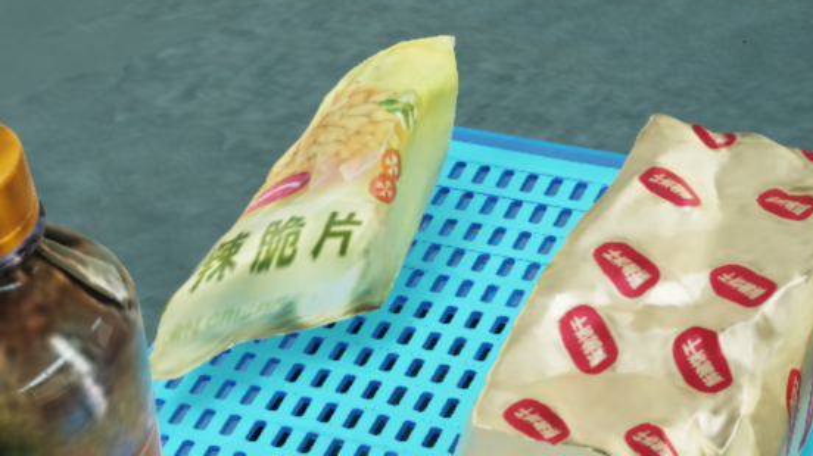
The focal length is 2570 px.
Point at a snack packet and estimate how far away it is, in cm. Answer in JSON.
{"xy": [386, 152], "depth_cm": 66.8}
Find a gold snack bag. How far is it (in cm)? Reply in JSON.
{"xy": [720, 258], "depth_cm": 65.7}
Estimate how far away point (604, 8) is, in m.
0.989
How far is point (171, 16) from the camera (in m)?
1.009
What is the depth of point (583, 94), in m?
0.946
